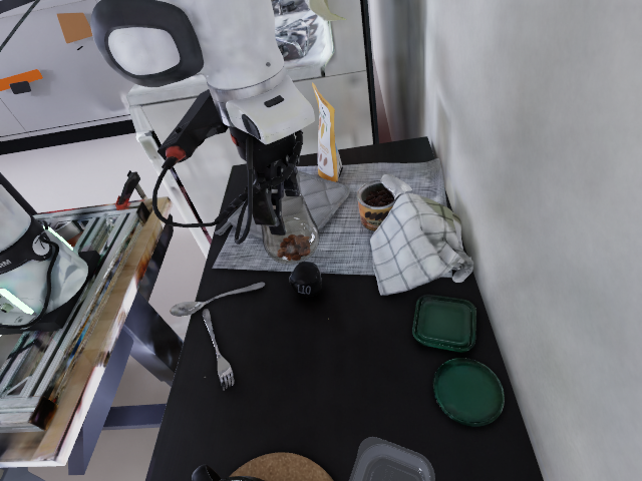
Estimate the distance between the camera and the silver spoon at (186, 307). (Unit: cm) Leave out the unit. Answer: 72.5
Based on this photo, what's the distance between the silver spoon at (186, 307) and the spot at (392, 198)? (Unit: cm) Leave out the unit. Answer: 44.0
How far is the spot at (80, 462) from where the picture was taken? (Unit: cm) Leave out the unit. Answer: 67.5
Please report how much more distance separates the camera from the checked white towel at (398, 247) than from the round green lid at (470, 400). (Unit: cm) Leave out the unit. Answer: 15.6
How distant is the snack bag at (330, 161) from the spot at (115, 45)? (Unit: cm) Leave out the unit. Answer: 54.3
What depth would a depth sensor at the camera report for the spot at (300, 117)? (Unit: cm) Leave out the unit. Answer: 41.0
